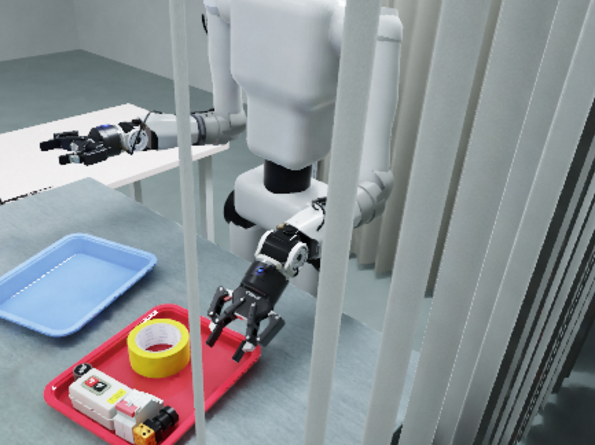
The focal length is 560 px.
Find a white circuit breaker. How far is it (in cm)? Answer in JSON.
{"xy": [138, 401], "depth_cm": 88.4}
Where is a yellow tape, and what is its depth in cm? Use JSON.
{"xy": [166, 366], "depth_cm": 99.5}
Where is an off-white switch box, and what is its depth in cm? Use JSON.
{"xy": [99, 407], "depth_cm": 88.8}
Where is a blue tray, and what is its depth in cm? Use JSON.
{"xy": [36, 304], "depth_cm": 116.7}
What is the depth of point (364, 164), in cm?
113.0
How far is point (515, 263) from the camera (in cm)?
94.2
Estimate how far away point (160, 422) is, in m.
0.890
